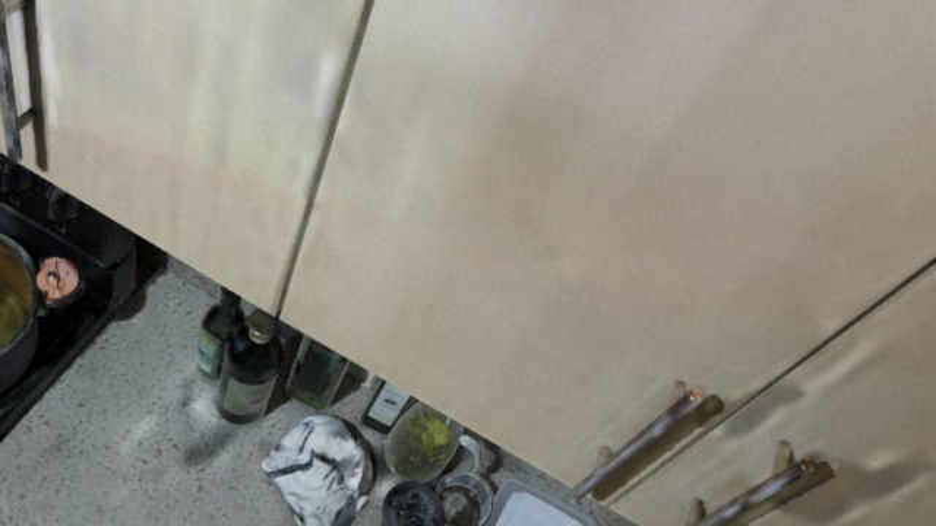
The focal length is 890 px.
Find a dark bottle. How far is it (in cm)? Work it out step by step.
Location: (261, 363)
Edge pixels: (222, 369), (274, 382)
Apparent span = √((274 − 222)² + (382 − 369)²) = 54 px
Physical span ≈ 7.5 cm
Distance = focal length × physical span / apparent span = 890 × 7.5 / 54 = 123.6 cm
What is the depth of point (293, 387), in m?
1.399
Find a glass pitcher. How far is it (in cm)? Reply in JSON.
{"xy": [413, 443], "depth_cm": 132.3}
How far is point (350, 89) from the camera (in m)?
0.595
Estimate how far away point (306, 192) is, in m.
0.685
